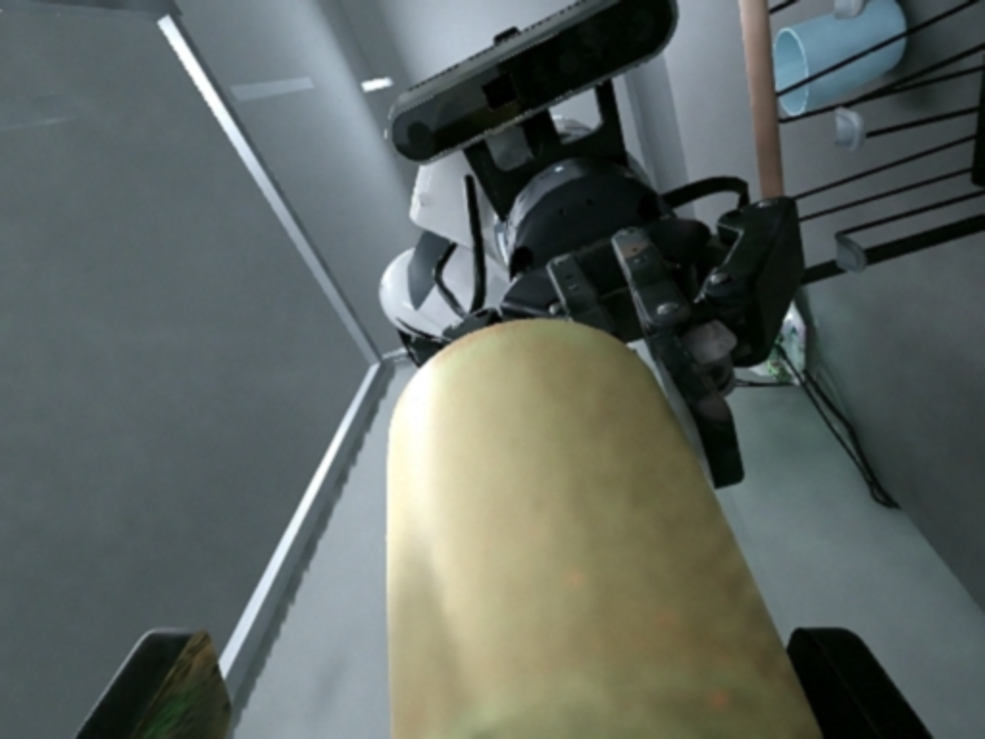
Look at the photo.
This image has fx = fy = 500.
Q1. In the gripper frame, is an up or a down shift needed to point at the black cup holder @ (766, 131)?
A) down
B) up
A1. B) up

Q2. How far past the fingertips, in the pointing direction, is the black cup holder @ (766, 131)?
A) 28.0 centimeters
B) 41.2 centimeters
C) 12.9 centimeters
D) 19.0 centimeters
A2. A) 28.0 centimeters

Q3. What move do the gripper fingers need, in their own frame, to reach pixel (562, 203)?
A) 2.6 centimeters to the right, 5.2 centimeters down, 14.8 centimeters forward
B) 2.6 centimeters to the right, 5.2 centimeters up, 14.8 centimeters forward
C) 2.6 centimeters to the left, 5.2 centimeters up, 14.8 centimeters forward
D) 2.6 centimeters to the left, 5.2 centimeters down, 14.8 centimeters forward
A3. B) 2.6 centimeters to the right, 5.2 centimeters up, 14.8 centimeters forward

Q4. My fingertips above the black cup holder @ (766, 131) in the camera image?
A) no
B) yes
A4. A) no

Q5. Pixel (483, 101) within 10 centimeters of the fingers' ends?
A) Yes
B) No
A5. B) No

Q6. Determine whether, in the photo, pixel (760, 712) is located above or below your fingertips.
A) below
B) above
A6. A) below

